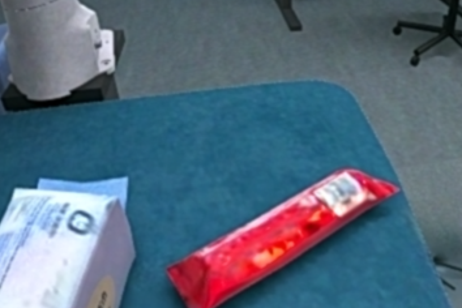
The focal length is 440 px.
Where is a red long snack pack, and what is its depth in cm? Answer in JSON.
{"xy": [208, 283], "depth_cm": 33.9}
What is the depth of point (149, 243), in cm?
42.5
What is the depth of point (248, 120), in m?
0.575
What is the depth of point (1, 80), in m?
0.765
